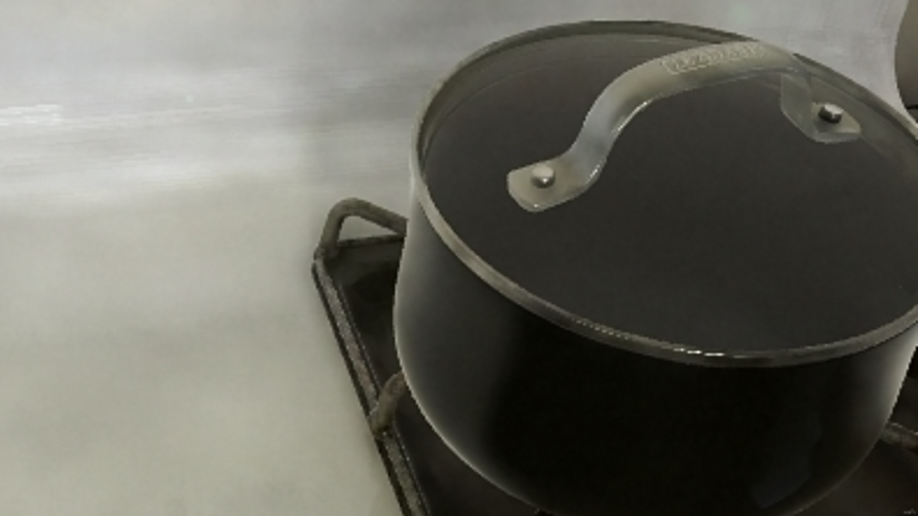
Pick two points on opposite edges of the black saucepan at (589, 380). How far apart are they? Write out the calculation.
Actual span ≈ 14.9 cm
Opposite edges: (395, 330), (869, 454)
Apparent span = √((869 - 395)² + (454 - 330)²) = 490 px
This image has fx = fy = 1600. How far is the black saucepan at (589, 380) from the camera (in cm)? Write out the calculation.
Distance = focal length × actual span / apparent span = 1600 × 14.9 / 490 = 48.7 cm
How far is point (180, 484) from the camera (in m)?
0.555
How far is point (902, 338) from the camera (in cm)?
45.2
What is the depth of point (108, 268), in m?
0.633
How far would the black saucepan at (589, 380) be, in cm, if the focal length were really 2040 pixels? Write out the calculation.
Distance = focal length × actual span / apparent span = 2040 × 14.9 / 490 = 62.0 cm
